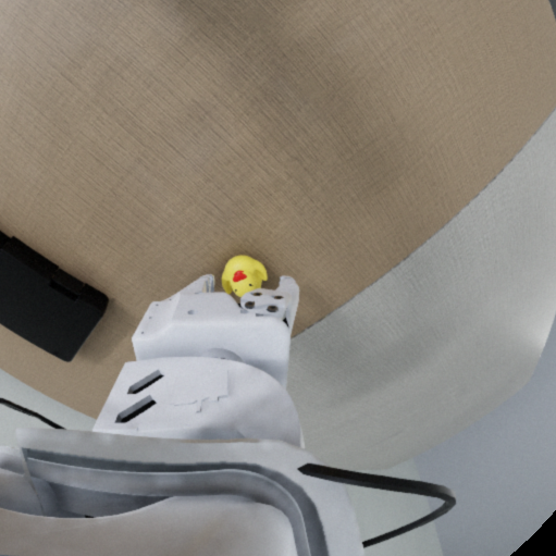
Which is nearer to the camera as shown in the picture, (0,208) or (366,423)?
(0,208)

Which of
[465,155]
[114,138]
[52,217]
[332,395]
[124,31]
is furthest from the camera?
[332,395]

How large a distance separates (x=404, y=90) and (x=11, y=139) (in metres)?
0.268

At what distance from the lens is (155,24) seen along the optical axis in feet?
0.336

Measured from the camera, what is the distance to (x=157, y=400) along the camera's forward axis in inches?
3.29

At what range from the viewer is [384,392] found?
0.439 meters

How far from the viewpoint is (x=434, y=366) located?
0.425 metres

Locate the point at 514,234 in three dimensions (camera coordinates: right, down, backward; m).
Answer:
(0.285, -0.037, -0.269)

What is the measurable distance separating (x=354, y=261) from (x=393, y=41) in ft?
0.552

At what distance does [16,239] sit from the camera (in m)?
0.162

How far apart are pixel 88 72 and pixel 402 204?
0.770ft

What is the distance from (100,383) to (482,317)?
1.742ft

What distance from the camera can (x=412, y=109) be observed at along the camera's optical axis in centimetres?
16.2

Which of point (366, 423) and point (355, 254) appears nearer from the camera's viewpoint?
point (355, 254)

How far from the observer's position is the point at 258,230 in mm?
201

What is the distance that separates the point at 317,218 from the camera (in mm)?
204

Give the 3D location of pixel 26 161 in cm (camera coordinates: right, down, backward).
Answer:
(-16.7, -7.3, -13.1)

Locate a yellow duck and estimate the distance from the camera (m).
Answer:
(239, 274), 0.194 m
